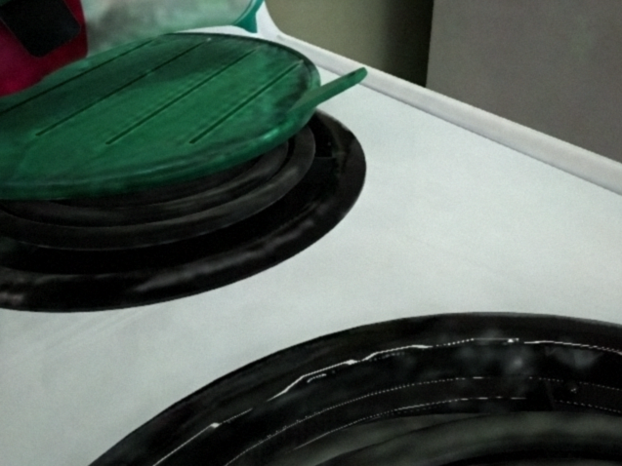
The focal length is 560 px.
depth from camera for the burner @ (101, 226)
About 188 mm

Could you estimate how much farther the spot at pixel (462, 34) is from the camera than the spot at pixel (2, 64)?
About 329 mm

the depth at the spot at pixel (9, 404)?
About 137 mm

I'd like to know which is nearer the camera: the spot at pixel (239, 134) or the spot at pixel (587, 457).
The spot at pixel (587, 457)

